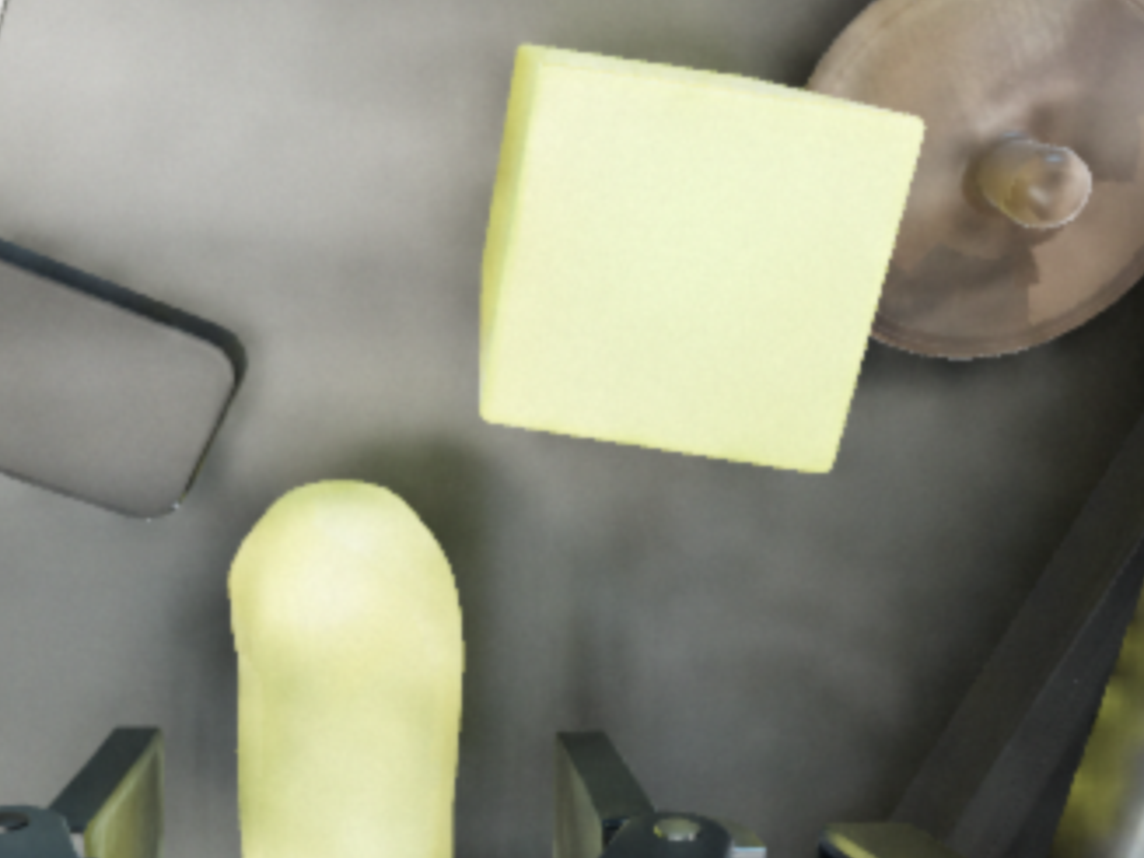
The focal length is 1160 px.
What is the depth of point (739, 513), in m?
0.16
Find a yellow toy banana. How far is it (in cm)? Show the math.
Location: (376, 852)
Opposite edges: (238, 747), (457, 747)
Apparent size = 457 - 238 = 219 px
Real size ≈ 2.9 cm
Distance = focal length × real size / apparent size = 1160 × 2.9 / 219 = 15.4 cm
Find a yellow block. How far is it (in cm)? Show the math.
Location: (652, 250)
Opposite edges: (661, 448), (722, 73)
Apparent size = √((722 - 661)² + (448 - 73)²) = 380 px
Real size ≈ 3.0 cm
Distance = focal length × real size / apparent size = 1160 × 3.0 / 380 = 9.2 cm
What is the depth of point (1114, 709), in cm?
14.9
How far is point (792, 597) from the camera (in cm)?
16.6
